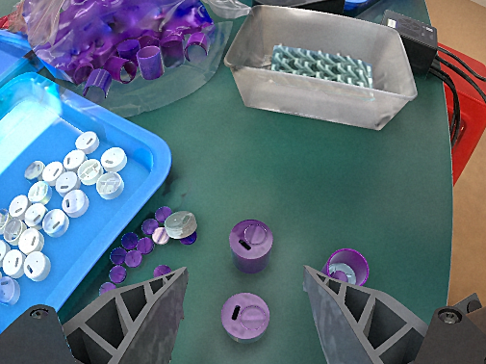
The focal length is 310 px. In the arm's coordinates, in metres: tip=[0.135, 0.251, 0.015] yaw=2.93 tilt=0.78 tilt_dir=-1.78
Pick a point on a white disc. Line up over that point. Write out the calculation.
White disc: at (73, 210)
Where the gripper would land: (246, 311)
Error right in the image ≈ -0.140 m
Error up in the image ≈ 0.074 m
Image right, in the arm's axes = (cos(yaw), sin(yaw)) = (cos(2.93), sin(2.93)) = (-0.978, 0.210)
Image up, in the arm's axes = (-sin(yaw), cos(yaw)) = (-0.210, -0.978)
Move = error right × image right + error up × image up = -0.140 × (-0.978, 0.210) + 0.074 × (-0.210, -0.978) = (0.121, -0.102) m
New position = tip + move = (0.135, 0.251) + (0.121, -0.102) = (0.256, 0.149) m
Distance to move = √(0.121² + (-0.102)²) = 0.158 m
Lined up before moving (within 0.02 m)? 0.158 ≥ 0.02, so no
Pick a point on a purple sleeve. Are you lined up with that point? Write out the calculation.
Purple sleeve: at (148, 61)
Where the gripper would land: (246, 311)
Error right in the image ≈ -0.107 m
Error up in the image ≈ 0.250 m
Image right, in the arm's axes = (cos(yaw), sin(yaw)) = (cos(2.93), sin(2.93)) = (-0.978, 0.210)
Image up, in the arm's axes = (-sin(yaw), cos(yaw)) = (-0.210, -0.978)
Move = error right × image right + error up × image up = -0.107 × (-0.978, 0.210) + 0.250 × (-0.210, -0.978) = (0.052, -0.267) m
New position = tip + move = (0.135, 0.251) + (0.052, -0.267) = (0.187, -0.016) m
Distance to move = √(0.052² + (-0.267)²) = 0.272 m
Lined up (within 0.02 m)? 0.272 ≥ 0.02, so no
